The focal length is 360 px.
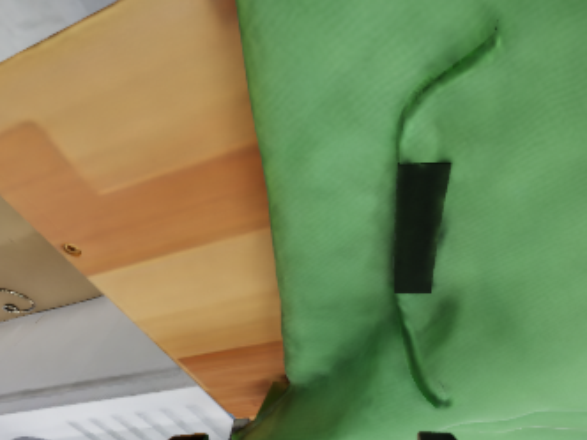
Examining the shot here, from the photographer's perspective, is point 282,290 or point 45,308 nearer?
point 282,290

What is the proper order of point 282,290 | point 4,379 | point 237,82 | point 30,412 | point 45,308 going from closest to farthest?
point 237,82 < point 282,290 < point 30,412 < point 4,379 < point 45,308

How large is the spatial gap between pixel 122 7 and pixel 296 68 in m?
0.048

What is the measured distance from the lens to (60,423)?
0.265m

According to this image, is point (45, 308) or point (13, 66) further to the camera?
point (45, 308)

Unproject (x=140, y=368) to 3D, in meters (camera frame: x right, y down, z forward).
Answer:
(-0.088, 0.088, 0.247)

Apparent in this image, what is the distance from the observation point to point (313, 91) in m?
0.084

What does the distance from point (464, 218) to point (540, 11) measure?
55 millimetres

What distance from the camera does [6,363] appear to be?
32.9 cm

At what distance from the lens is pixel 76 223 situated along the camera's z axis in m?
0.146

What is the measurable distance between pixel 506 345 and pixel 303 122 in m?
0.097

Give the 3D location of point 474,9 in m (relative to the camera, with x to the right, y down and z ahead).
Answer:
(0.040, -0.046, 0.069)

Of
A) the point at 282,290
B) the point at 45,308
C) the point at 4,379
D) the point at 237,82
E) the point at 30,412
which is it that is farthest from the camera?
the point at 45,308

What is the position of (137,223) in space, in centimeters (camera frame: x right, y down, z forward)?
(-5.3, 0.0, 14.0)

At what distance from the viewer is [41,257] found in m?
0.315

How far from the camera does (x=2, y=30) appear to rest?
0.726m

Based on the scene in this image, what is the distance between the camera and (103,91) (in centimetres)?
10.9

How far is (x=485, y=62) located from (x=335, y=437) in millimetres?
129

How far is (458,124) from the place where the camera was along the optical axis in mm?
85

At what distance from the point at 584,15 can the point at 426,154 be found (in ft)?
0.148

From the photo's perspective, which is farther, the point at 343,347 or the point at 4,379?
the point at 4,379

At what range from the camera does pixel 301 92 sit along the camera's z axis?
0.085m
